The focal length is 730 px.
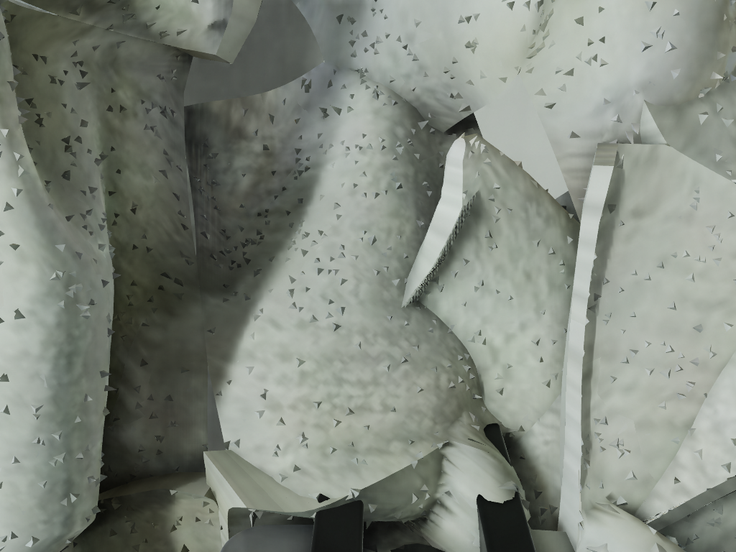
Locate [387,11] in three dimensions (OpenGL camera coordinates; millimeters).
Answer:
(4, 52, -144)

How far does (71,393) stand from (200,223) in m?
0.053

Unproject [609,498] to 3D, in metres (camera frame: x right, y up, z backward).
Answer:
(0.035, -0.032, -0.106)

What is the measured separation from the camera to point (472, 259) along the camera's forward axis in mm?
122

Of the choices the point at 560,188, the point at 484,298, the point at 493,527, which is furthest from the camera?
the point at 560,188

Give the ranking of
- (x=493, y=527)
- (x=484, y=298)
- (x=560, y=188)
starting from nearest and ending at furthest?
(x=493, y=527) → (x=484, y=298) → (x=560, y=188)

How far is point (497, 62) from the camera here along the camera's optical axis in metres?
0.129

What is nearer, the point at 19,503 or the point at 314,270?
the point at 19,503

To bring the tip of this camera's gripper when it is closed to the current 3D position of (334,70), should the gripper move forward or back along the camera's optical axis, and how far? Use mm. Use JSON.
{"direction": "forward", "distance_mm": 21}

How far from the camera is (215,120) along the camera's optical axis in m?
0.161

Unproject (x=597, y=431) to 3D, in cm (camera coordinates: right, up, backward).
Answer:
(3.4, -2.3, -11.0)

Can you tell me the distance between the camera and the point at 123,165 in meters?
0.140

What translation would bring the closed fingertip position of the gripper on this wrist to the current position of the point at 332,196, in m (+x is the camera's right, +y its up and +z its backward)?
(-0.014, 0.051, -0.006)

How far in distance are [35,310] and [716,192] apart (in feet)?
0.338

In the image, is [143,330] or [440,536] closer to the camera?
[440,536]

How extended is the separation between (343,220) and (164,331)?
39 mm

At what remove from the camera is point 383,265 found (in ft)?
0.427

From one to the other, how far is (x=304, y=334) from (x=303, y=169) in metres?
0.044

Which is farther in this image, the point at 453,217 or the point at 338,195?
the point at 338,195

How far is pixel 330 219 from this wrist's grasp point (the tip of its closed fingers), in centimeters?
4.8

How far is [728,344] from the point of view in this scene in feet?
0.371

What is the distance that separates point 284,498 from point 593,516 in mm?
45

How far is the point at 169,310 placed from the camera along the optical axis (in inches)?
5.43

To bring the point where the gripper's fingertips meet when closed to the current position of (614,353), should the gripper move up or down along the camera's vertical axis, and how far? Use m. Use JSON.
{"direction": "up", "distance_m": 0.023}

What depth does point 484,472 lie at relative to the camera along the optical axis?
0.113 meters

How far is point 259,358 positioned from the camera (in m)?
0.124

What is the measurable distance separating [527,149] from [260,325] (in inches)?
8.57
